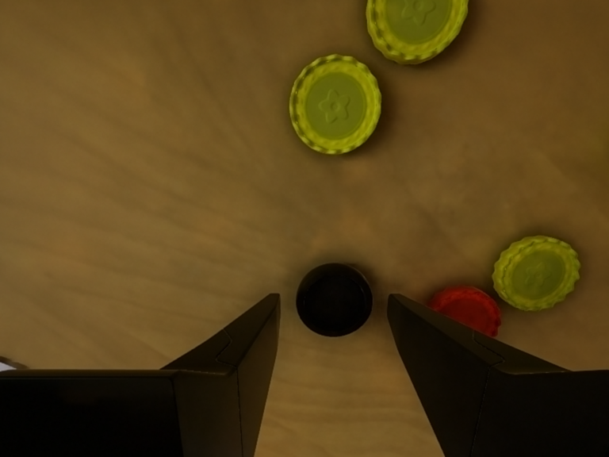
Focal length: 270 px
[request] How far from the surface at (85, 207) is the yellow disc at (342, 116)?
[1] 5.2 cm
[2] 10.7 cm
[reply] [2]
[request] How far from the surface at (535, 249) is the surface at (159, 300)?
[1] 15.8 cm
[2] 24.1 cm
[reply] [1]
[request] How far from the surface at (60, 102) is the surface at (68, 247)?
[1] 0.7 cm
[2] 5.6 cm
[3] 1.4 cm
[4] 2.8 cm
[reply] [2]
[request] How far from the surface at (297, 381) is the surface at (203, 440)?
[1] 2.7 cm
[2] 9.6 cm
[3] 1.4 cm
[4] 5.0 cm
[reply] [2]
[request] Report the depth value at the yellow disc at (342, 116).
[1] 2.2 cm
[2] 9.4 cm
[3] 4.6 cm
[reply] [2]
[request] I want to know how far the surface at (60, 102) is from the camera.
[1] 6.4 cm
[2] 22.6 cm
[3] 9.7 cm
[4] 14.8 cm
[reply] [3]
